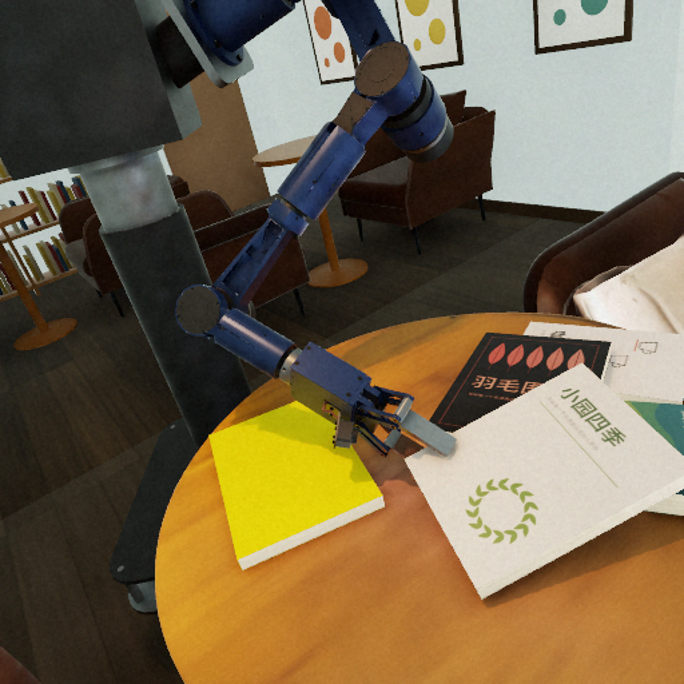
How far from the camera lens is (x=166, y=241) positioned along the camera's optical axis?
96.3 cm

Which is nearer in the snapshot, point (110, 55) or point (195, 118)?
point (110, 55)

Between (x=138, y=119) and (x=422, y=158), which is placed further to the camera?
(x=138, y=119)

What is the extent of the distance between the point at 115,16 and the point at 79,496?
1.65 m

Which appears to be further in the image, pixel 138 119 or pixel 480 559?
pixel 138 119

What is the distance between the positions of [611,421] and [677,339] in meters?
0.27

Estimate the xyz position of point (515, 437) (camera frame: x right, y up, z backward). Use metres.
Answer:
(0.174, -0.096, -0.545)

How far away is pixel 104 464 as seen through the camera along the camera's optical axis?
2056mm

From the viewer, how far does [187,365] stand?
106.9 cm

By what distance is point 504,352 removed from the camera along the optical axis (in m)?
0.73

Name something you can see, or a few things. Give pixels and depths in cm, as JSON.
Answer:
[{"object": "yellow book", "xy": [270, 512], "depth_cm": 59.9}, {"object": "white book", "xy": [517, 454], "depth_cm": 53.1}]

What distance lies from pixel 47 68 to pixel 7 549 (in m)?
1.59

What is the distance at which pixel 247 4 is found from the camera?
0.78m

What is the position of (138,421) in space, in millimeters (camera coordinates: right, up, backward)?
(-853, -333, -2267)

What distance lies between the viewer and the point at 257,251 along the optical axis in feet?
2.24

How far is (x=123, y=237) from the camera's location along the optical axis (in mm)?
940

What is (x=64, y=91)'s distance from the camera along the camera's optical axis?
0.82 meters

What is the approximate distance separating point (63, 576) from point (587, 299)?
1626 millimetres
